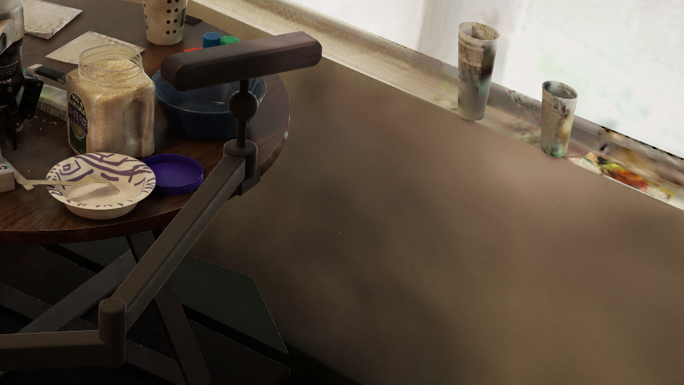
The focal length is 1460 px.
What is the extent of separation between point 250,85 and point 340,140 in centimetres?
75.2

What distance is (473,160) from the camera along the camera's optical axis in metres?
2.770

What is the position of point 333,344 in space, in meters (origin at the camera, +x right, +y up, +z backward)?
(-0.019, -0.337, -3.225)

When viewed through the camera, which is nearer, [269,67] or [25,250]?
[269,67]

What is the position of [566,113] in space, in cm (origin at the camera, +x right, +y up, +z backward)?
(39.9, 13.9, -258.4)

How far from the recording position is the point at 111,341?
1272 mm

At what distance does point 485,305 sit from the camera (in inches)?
113.79

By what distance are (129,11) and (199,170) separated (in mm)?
563

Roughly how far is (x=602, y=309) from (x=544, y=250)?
15.4 cm

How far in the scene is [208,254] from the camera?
133.32 inches

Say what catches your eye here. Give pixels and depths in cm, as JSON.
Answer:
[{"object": "large jar", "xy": [113, 120], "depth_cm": 203.7}, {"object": "cup", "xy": [556, 128], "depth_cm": 260.2}, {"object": "utensil", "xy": [94, 179], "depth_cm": 199.4}]

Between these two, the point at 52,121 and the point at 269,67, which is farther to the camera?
the point at 52,121

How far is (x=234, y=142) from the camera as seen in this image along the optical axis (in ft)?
5.075

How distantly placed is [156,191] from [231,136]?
19.3 centimetres

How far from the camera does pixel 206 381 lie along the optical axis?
92.86 inches

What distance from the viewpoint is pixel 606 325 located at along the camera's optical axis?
2716mm

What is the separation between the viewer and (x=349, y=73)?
2889 millimetres

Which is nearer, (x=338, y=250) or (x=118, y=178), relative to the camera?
(x=118, y=178)
